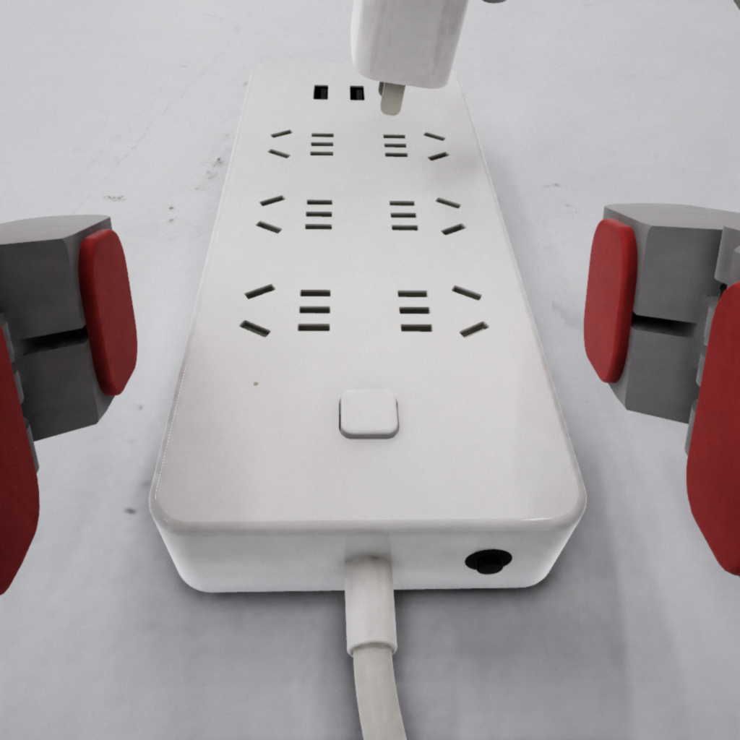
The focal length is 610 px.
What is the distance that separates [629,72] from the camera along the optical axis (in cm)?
33.3

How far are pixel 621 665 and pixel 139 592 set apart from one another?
0.341ft

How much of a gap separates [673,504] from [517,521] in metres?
0.061

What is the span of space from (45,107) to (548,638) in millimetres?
301

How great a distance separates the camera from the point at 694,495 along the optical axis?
0.078m

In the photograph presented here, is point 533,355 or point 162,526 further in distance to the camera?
point 533,355

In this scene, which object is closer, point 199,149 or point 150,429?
point 150,429

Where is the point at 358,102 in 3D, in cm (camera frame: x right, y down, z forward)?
(-0.4, -10.1, 23.0)

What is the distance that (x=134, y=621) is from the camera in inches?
5.09

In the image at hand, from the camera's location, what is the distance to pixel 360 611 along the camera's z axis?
114mm

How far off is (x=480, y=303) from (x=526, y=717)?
0.093m

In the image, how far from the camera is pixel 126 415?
6.52 inches

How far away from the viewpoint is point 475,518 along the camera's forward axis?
0.378ft

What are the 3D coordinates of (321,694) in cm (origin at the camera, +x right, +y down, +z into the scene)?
(-1.0, 6.4, 12.1)

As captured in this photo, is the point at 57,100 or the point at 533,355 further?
the point at 57,100

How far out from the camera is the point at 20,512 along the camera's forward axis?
7.3cm

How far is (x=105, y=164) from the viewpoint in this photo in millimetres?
251
